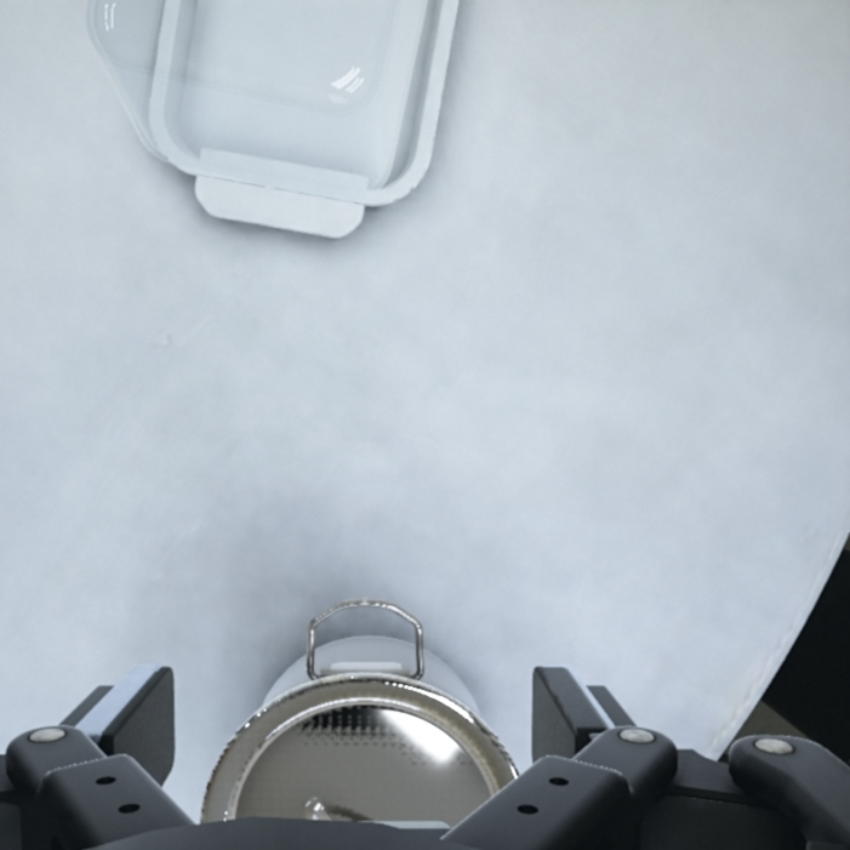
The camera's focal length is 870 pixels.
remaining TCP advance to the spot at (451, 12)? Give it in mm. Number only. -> 114
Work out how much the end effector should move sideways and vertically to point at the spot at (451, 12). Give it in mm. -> right by 29, up by 194
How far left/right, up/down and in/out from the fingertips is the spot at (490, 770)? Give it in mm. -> right by 37, down by 41, forward by 62
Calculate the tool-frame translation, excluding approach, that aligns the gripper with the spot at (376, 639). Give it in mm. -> right by 4, down by 19
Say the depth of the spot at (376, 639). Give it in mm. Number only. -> 308
